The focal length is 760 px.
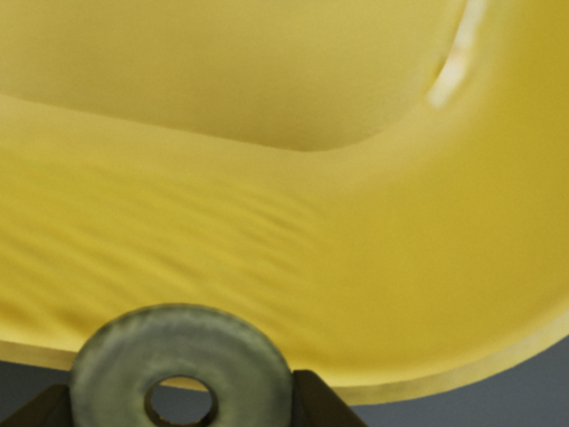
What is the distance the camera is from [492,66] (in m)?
0.17

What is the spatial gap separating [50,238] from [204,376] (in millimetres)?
57

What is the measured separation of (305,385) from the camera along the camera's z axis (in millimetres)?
98

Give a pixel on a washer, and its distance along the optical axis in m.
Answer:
(104,383), 0.104 m

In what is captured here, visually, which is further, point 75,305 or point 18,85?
point 18,85

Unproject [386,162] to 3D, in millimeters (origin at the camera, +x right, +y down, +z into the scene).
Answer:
(23, -12, 180)

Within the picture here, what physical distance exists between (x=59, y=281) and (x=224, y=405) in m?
0.05

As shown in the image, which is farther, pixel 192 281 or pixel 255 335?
pixel 192 281

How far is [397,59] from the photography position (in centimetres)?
17.1

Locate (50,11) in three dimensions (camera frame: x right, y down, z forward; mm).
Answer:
(-50, -43, 161)

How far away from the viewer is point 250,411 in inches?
4.21

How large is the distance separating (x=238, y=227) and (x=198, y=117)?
0.03 m

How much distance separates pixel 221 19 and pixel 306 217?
0.154ft

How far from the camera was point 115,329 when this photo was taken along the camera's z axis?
10.0 centimetres

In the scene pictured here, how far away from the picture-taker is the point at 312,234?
166 mm

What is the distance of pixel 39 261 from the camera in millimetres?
140

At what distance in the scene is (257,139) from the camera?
17.7cm

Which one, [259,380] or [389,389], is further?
[389,389]
